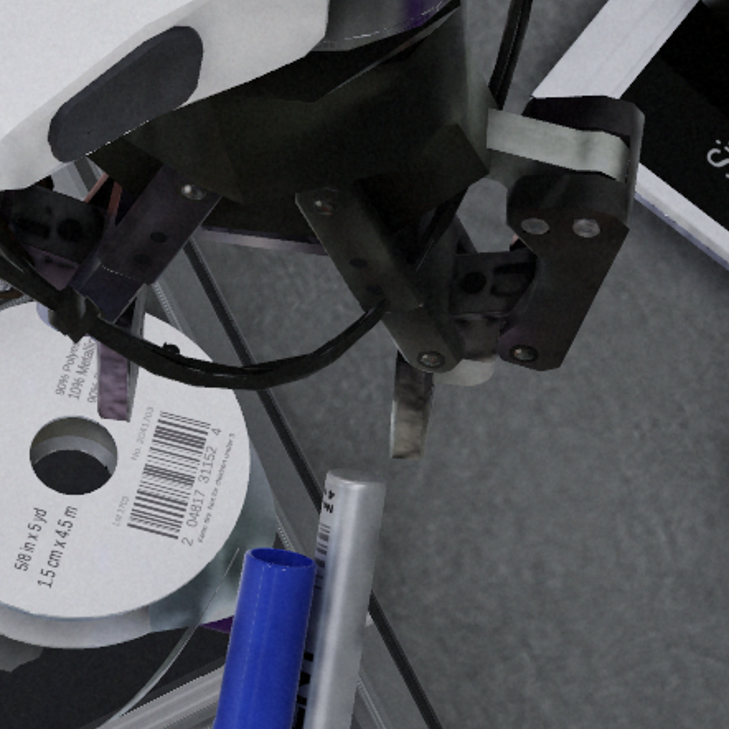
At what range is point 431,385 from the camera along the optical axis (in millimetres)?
1234

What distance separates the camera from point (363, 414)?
57.60 inches

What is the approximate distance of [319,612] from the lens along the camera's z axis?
1.39 m

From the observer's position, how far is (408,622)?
1.45 metres

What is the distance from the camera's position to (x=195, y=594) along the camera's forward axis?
1424 mm

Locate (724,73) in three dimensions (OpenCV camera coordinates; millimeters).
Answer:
(85, -69, 1462)

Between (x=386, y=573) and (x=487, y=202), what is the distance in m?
0.09

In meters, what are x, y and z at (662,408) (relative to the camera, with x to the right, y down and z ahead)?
(0.070, 0.010, 1.463)

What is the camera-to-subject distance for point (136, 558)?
1.42m

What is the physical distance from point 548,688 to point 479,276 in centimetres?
25.3

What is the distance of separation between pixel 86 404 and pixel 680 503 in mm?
143

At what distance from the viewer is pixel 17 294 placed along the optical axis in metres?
1.22

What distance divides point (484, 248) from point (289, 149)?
34.3 cm

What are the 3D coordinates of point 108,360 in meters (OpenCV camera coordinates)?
(-0.051, -0.001, 1.238)

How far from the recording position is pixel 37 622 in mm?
1426

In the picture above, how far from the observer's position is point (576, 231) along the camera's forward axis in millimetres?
1170

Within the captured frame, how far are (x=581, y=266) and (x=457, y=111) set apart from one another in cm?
4.7
